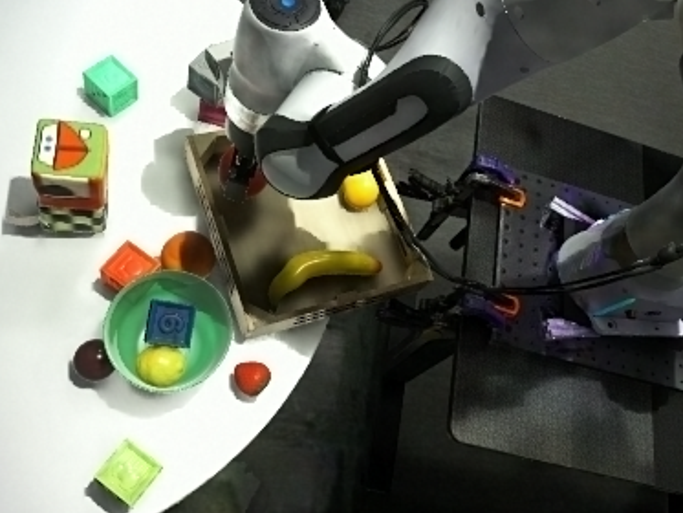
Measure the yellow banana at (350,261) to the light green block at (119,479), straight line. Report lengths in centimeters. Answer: Approximately 41.2 centimeters.
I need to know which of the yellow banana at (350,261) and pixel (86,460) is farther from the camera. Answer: The yellow banana at (350,261).
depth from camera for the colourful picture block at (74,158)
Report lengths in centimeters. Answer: Approximately 77.1 centimeters.
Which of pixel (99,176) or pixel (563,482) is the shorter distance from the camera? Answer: Pixel (99,176).
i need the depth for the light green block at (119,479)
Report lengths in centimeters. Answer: Approximately 75.0 centimeters.
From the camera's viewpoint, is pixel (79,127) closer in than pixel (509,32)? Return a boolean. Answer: False
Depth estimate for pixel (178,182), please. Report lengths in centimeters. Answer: Approximately 96.9 centimeters.
